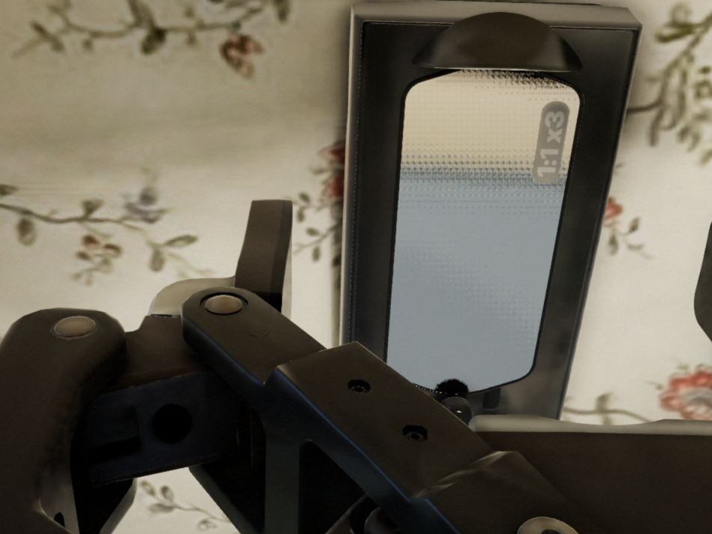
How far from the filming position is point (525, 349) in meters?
0.22

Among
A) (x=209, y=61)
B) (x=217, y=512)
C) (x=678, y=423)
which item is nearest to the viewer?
(x=678, y=423)

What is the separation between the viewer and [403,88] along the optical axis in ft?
0.60

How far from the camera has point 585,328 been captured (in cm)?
23.6

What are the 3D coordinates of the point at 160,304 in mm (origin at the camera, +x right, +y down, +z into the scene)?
(-28, 5, 127)

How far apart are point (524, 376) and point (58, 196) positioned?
122mm

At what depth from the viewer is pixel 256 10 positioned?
185mm

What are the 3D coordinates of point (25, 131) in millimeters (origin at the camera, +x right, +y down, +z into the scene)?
(-71, -29, 192)

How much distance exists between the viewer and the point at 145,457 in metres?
0.11

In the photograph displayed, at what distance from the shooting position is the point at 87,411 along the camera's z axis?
0.11 meters

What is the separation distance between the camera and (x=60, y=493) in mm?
93

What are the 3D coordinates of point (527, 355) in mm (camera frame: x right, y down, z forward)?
(43, 22, 222)

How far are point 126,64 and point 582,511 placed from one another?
0.14 m

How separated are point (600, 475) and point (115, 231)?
15.0 centimetres

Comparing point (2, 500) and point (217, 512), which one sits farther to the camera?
point (217, 512)

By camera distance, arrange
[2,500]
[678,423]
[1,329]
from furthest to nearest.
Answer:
[1,329], [678,423], [2,500]

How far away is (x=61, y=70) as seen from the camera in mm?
188

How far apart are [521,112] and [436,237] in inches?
1.36

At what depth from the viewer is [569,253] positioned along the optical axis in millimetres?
206

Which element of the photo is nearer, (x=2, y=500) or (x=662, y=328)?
(x=2, y=500)

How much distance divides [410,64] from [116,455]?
104 millimetres

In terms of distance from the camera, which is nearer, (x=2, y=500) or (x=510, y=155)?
(x=2, y=500)

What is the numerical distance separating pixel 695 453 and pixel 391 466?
1.43 inches
